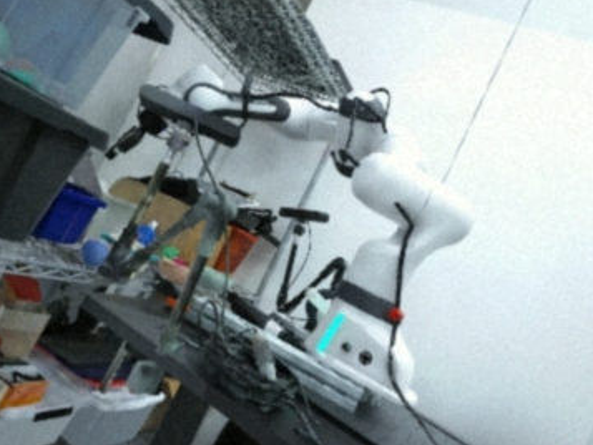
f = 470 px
the point at (530, 151) depth value:
5.5ft
greater camera distance (the point at (406, 67), the point at (570, 384)):
the point at (406, 67)
the point at (568, 22) distance from viewpoint:
5.7ft
the point at (494, 128) z-depth:
5.7ft
the point at (298, 135) z-depth:
4.0ft
estimated 3D distance, the point at (258, 128) to the point at (298, 135):
3.0ft
depth at the point at (258, 128):
6.9ft
